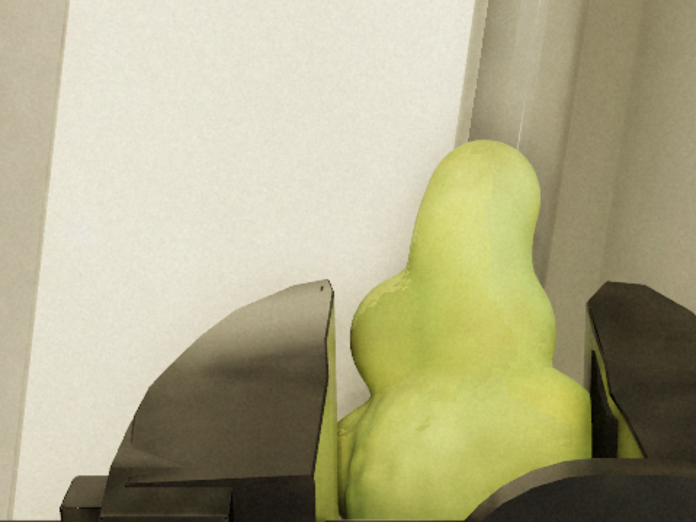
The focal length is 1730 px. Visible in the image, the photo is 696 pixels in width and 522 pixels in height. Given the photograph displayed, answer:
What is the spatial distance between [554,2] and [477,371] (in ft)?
0.157

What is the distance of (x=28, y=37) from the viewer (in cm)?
88.5

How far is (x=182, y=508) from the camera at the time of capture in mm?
128

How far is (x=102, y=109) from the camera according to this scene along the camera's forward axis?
0.201 m

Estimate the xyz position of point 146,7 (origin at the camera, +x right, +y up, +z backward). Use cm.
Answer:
(-2.3, 2.9, -19.9)

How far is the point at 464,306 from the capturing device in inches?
6.43

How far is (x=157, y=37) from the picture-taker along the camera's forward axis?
0.654 ft

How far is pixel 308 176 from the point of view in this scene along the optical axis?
20.0 cm

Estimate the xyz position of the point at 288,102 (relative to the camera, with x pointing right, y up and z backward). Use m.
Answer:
(-0.007, 0.018, -0.199)

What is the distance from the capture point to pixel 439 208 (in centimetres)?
16.8

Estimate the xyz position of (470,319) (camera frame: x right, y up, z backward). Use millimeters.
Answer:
(12, -5, -163)

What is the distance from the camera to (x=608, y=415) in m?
0.144

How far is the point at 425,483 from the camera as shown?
0.523ft

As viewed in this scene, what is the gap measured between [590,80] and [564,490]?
0.310 ft

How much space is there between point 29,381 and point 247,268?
0.029 m

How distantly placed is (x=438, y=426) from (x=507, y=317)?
0.041 ft

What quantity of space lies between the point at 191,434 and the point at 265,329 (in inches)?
0.83

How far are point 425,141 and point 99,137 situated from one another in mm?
37
